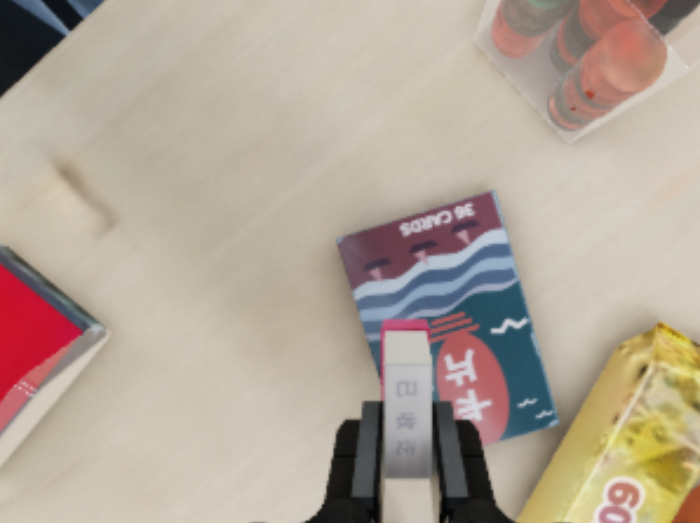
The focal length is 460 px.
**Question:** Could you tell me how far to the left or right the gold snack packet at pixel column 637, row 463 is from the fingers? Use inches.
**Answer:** Roughly 5.1 inches to the right.

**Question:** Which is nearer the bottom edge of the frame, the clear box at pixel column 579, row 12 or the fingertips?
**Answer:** The fingertips are closer to the bottom edge than the clear box at pixel column 579, row 12.

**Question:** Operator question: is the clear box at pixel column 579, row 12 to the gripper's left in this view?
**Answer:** no

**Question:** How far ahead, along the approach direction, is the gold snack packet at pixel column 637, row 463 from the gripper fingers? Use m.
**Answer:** 0.080 metres forward.

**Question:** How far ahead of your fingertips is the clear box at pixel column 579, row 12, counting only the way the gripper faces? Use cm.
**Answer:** Around 11.3 centimetres forward.

